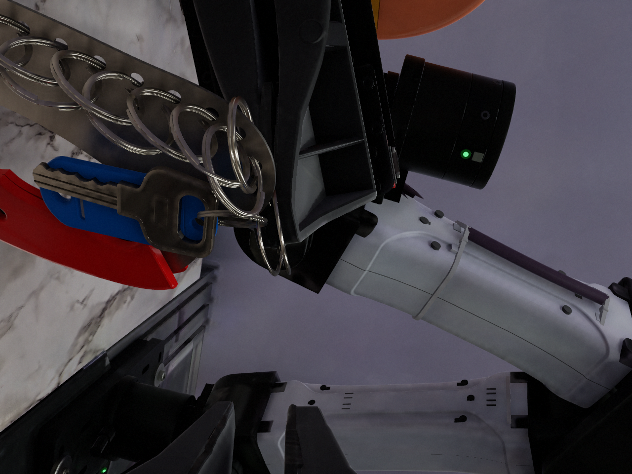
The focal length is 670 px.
Input: What depth does the camera see point (620, 383) at?
Output: 399 mm
Input: What depth does the camera see point (397, 462) at?
Output: 483 mm
Input: What depth does the camera see point (494, 387) at?
Output: 469 mm
Input: What depth does the camera see point (155, 211) at?
Output: 171 mm
Input: What depth does the camera see point (153, 267) at?
Output: 203 mm
